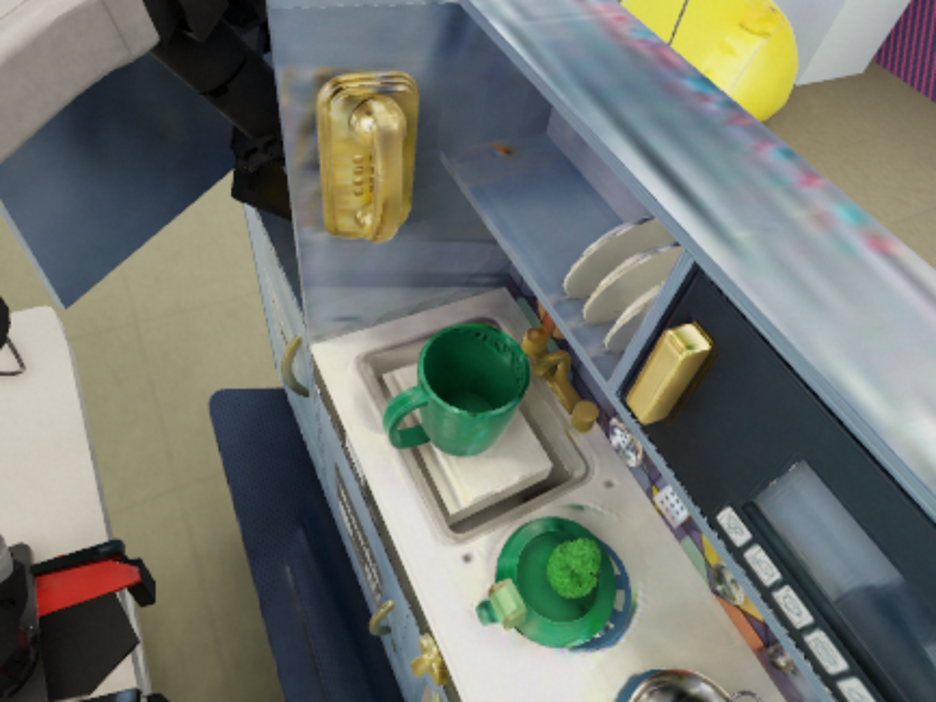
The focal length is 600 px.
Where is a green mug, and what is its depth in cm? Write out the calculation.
Position in the image: (480, 368)
Opposite edges: (431, 442), (500, 330)
Apparent span = √((500 − 431)² + (442 − 330)²) = 132 px
Physical span ≈ 12.1 cm
Distance = focal length × physical span / apparent span = 600 × 12.1 / 132 = 55.0 cm
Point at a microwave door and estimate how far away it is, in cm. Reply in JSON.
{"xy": [841, 545], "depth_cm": 27.4}
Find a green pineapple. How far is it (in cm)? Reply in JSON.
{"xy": [576, 556], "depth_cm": 46.1}
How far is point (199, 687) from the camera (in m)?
1.138
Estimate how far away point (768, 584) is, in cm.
31.0
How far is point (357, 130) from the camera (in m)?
0.418
